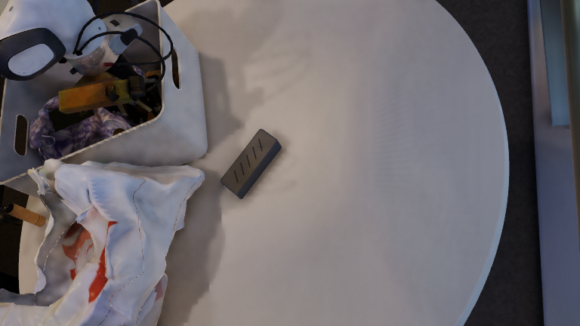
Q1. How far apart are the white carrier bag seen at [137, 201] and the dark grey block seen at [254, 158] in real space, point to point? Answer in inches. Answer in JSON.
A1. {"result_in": 8.5}

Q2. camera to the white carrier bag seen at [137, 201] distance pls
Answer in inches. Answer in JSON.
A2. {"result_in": 39.2}

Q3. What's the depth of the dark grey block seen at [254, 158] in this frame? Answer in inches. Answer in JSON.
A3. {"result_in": 42.0}

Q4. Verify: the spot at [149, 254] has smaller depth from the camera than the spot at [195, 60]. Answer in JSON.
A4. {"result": true}

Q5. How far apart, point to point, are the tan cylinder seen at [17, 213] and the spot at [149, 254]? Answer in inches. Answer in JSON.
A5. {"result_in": 16.3}

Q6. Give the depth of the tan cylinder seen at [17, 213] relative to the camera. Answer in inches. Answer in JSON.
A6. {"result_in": 47.3}

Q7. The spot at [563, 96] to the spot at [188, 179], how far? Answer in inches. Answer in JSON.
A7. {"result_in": 38.8}

